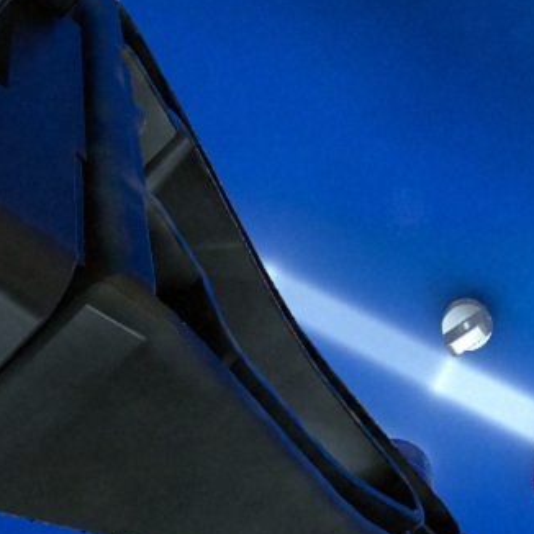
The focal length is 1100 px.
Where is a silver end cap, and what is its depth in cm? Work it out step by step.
Position in the image: (466, 334)
Edges: (456, 301), (474, 350)
Apparent span = √((474 − 456)² + (350 − 301)²) = 52 px
Real span ≈ 1.2 cm
Depth = focal length × real span / apparent span = 1100 × 1.2 / 52 = 25.4 cm
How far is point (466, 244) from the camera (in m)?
0.238
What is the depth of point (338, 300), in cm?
24.3
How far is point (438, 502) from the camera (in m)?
0.137
